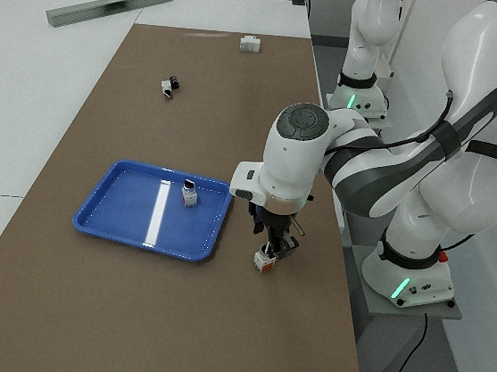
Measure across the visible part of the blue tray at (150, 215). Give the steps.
True span ≈ 33.1 cm
Edges: (92, 190), (221, 224)
Apparent span = √((221 - 92)² + (224 - 190)²) = 133 px
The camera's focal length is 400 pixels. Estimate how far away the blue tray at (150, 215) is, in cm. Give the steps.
Depth = focal length × true span / apparent span = 400 × 33.1 / 133 = 99.5 cm
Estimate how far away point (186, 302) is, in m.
0.821
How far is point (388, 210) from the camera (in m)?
0.575
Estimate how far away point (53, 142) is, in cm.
117.1
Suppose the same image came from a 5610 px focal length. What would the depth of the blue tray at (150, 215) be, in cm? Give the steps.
Depth = focal length × true span / apparent span = 5610 × 33.1 / 133 = 1396.2 cm
